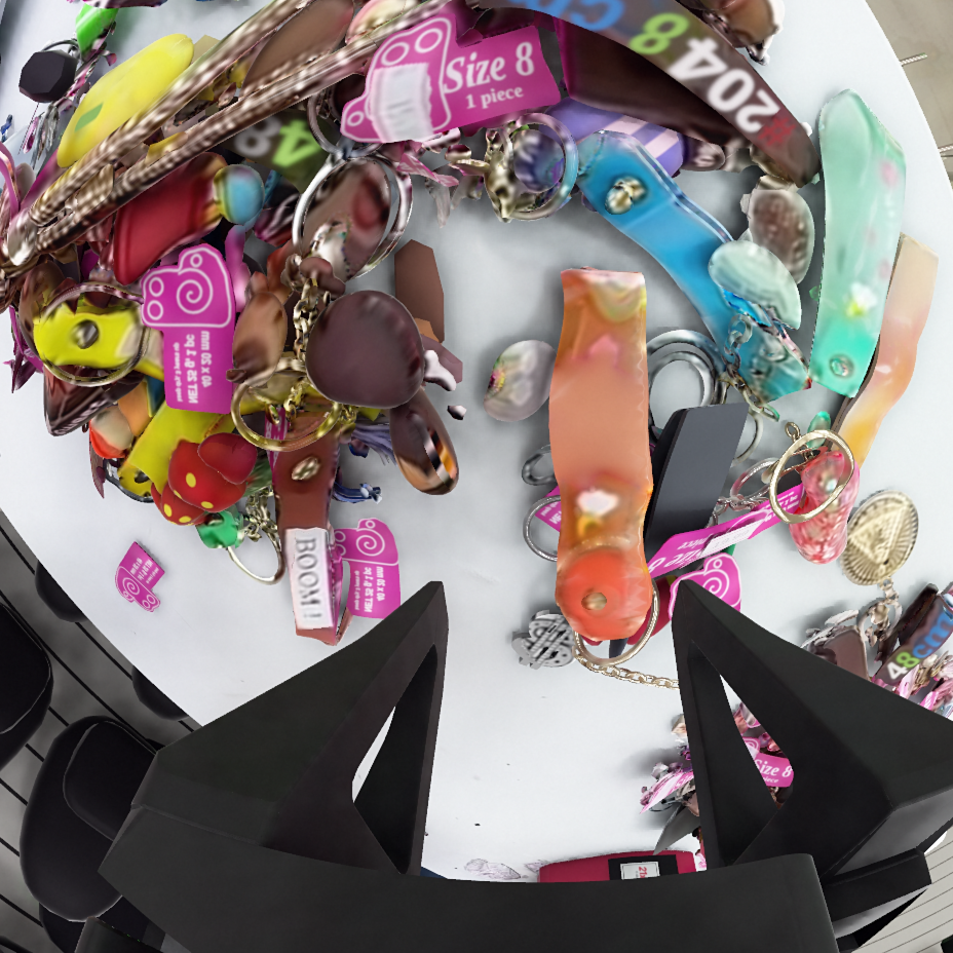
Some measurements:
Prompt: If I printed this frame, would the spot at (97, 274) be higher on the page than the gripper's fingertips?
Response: Yes.

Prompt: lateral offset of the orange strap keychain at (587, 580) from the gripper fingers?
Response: For the orange strap keychain at (587, 580): 0.3 inches right.

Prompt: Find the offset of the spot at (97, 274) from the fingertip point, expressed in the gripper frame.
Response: 4.5 inches left, 3.3 inches up and 0.5 inches forward in the gripper frame.

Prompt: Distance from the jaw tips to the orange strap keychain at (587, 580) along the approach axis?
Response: Close to 0.8 inches.

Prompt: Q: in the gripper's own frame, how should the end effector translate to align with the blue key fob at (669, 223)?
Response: Adjust 1.1 inches right and 3.2 inches up.

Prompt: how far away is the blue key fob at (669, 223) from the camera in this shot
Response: Roughly 4.5 inches from the viewpoint.

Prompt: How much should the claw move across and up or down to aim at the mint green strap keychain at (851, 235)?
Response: About 3.2 inches right and 3.4 inches up.

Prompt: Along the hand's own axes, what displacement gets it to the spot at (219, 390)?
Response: Measured from the fingertips in the gripper frame, the spot at (219, 390) lies 3.6 inches left, 1.7 inches up and 1.1 inches forward.

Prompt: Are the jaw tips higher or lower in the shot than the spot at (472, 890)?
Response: In the shot, the jaw tips appear higher than the spot at (472, 890).

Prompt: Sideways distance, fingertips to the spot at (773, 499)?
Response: About 2.5 inches right.

